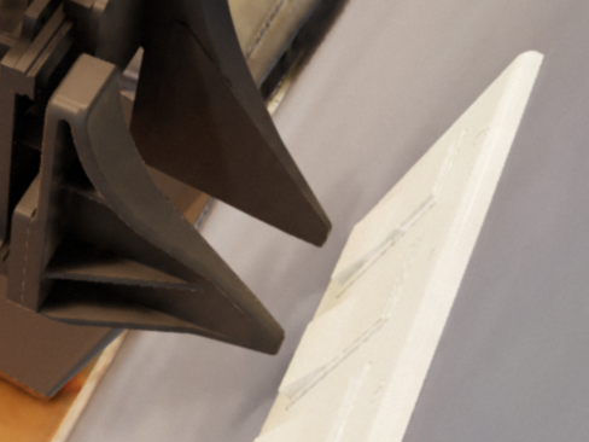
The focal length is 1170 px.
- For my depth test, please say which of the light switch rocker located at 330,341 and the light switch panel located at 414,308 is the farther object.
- The light switch rocker
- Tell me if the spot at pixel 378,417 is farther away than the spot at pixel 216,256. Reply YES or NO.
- NO
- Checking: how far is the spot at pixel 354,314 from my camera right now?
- 344 millimeters
